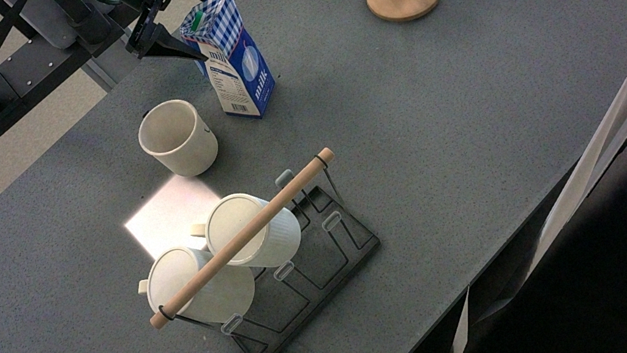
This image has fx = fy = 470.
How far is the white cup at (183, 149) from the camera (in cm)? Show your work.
True size ~ 12.1 cm
Edge pixels: (154, 107), (200, 173)
Size in the image = sqrt((200 - 154)**2 + (173 - 107)**2) = 80 px
Depth = focal length * true size / size in the image = 470 * 12.1 / 80 = 71.1 cm
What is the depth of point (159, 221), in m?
0.731
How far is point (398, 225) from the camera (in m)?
0.637
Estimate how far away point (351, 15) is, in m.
0.820
